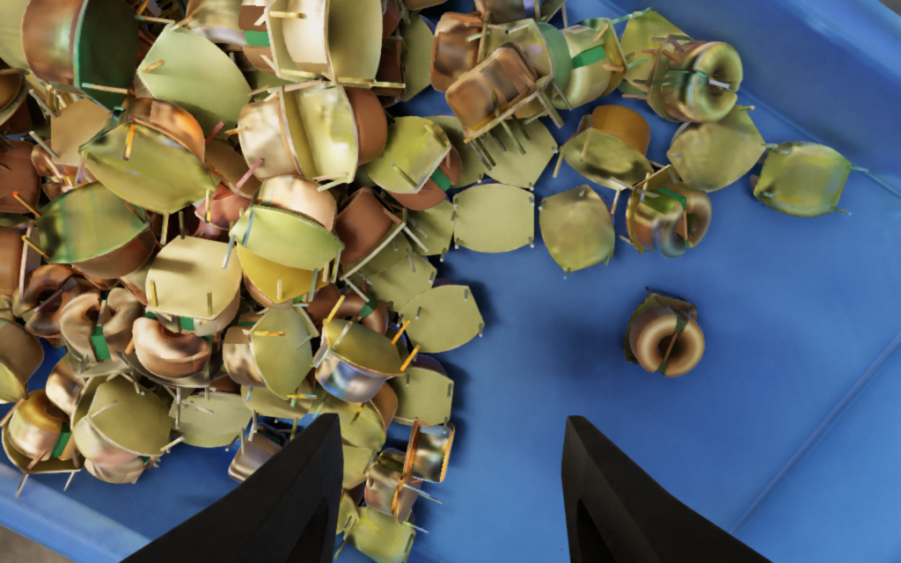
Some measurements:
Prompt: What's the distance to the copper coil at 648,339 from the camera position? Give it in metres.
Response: 0.240 metres or so.

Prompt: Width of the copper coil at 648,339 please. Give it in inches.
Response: 1.2 inches, roughly.

